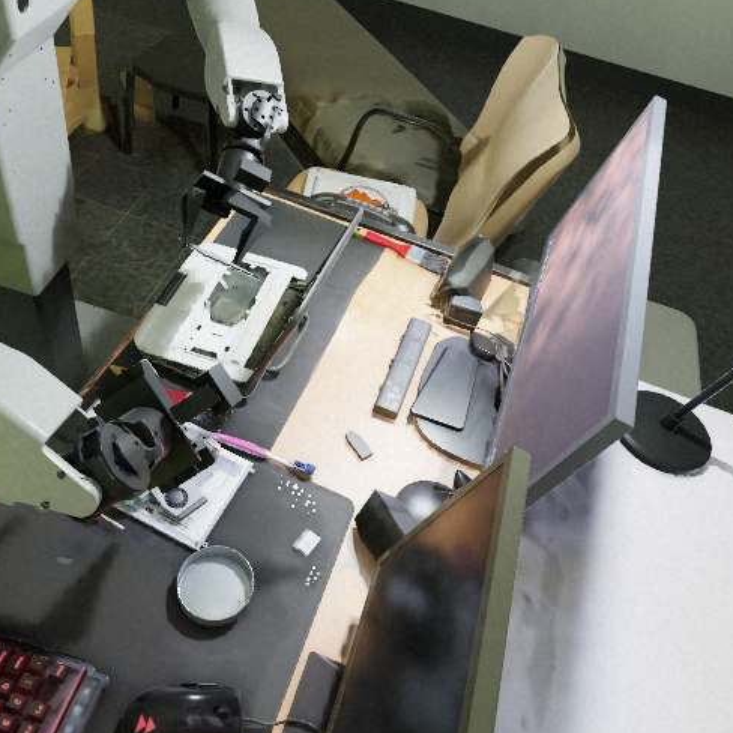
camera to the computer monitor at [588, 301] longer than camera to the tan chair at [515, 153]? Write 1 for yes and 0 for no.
0
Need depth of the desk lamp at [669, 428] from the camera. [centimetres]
About 111.6 cm
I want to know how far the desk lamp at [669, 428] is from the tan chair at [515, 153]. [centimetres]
About 59.4 cm
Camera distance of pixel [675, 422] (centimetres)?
About 110.6 cm
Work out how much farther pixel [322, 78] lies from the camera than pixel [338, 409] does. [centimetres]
About 162.0 cm
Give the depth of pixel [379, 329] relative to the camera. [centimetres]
About 109.8 cm
